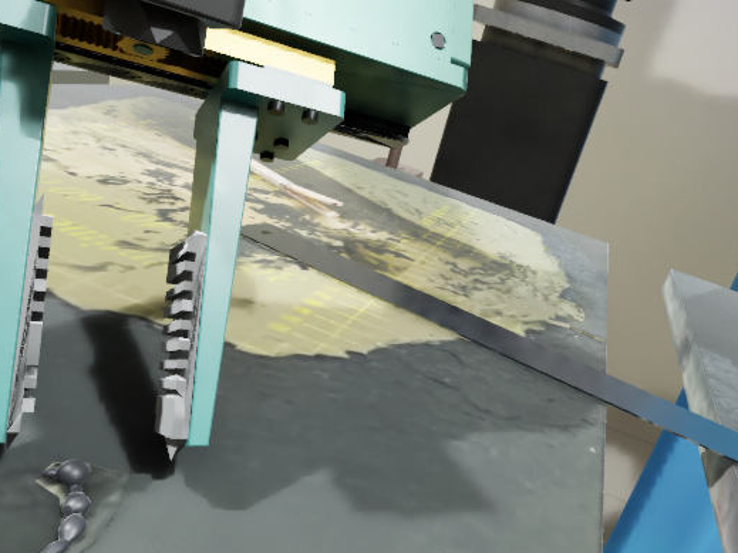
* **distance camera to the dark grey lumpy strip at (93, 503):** 14.1cm
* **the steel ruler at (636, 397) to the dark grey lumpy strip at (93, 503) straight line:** 19.7cm
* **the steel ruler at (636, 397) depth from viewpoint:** 25.5cm
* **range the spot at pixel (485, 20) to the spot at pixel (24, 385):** 60.7cm
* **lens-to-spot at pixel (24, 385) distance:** 13.2cm
